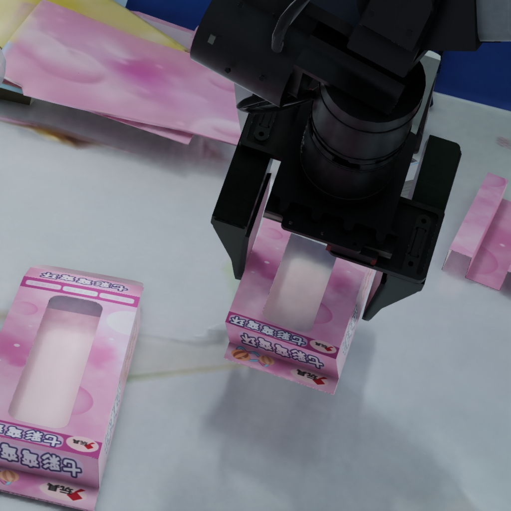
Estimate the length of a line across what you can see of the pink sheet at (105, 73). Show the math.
Real size: about 19.5 cm
Edges: (9, 38), (239, 123)
Size in pixels = sqrt((239 - 9)^2 + (123 - 38)^2) = 245 px
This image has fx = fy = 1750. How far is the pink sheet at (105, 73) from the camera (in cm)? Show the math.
Distance from the camera = focal length * real size / size in pixels = 1750 * 19.5 / 245 = 139.3 cm
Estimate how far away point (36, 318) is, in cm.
107.5
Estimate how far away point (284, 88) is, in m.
0.96
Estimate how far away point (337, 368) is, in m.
1.02
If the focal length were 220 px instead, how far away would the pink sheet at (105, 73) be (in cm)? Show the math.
Distance from the camera = focal length * real size / size in pixels = 220 * 19.5 / 245 = 17.5 cm
